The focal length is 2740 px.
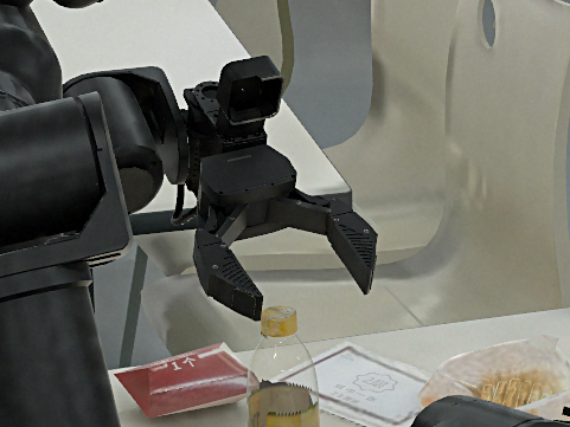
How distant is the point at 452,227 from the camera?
367.7cm

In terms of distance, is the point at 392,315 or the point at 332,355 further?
the point at 392,315

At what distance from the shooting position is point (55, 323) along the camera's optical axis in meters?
1.752

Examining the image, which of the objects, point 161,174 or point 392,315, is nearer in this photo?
point 161,174

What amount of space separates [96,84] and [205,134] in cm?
10.8

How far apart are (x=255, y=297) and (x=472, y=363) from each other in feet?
1.112

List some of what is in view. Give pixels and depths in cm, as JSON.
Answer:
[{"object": "clear tea bottle", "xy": [277, 426], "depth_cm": 228.0}, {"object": "red food package", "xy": [206, 375], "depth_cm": 252.7}]

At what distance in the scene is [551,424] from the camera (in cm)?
182.0

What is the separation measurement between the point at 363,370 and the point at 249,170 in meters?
0.345

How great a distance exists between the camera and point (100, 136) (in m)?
1.771

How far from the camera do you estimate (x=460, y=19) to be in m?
3.568

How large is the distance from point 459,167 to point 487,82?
0.155 m

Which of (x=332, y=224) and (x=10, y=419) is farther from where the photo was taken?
(x=332, y=224)

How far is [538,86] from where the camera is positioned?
3.372 metres

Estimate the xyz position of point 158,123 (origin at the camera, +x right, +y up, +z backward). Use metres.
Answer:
(-0.114, 0.081, -2.463)

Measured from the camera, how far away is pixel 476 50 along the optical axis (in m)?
3.538

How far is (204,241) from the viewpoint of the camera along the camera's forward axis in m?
2.280

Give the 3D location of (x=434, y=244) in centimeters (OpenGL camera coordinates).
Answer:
(20.2, -4.2, -370.6)
